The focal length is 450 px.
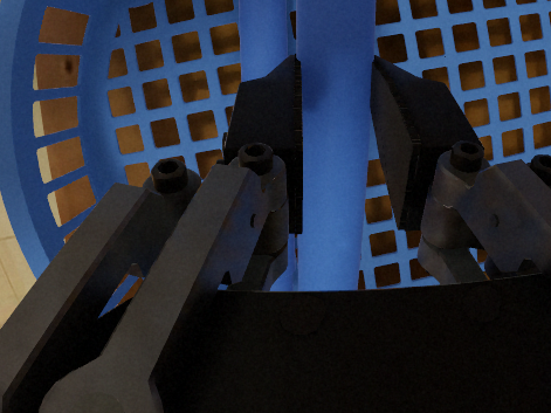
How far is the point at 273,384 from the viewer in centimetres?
4.2

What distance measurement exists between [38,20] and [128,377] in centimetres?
17.0

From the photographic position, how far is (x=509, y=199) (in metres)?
0.053

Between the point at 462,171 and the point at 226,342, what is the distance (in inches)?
1.73

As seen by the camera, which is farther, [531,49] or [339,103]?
[531,49]

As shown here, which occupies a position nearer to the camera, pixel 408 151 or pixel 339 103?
pixel 408 151

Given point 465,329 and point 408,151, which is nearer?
point 465,329

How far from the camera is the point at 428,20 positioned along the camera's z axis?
19.2 cm

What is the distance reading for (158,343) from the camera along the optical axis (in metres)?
0.038

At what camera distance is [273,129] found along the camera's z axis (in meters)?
0.079

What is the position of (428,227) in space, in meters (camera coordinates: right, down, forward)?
(0.026, 0.004, 0.076)

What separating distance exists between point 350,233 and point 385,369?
0.095 metres

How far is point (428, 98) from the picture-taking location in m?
0.087

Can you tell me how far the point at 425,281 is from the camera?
9.29 inches

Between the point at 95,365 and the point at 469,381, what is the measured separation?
1.35 inches

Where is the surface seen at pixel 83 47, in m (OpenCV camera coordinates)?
(-0.093, -0.072, 0.192)

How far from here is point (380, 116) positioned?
0.103 m
